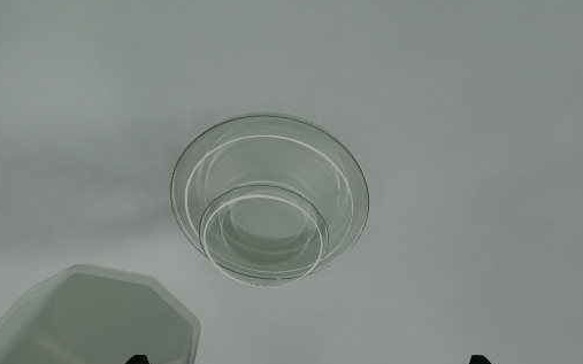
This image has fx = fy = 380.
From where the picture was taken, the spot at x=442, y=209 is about 20.9 cm away.
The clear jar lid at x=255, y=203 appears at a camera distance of 15.6 cm.
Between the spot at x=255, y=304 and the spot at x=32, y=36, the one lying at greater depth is the spot at x=255, y=304.
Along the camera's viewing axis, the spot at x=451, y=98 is 17.6 cm out.
